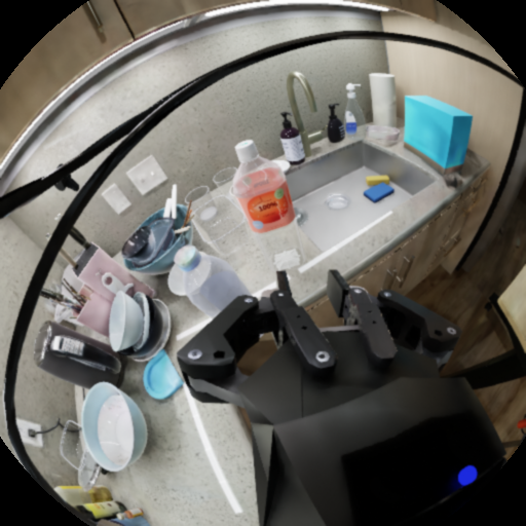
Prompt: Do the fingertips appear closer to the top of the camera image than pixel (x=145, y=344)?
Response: yes

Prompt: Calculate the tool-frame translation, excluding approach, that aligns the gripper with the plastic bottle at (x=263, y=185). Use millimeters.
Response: 36 to the left; 75 up

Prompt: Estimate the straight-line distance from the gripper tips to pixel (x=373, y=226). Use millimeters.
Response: 438

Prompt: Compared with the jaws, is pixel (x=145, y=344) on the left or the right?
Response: left

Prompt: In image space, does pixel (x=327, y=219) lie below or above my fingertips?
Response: above

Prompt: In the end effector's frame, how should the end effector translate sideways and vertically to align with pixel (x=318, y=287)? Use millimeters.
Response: 86 to the right; 136 down

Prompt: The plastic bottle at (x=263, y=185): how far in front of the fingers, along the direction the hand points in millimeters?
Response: 188

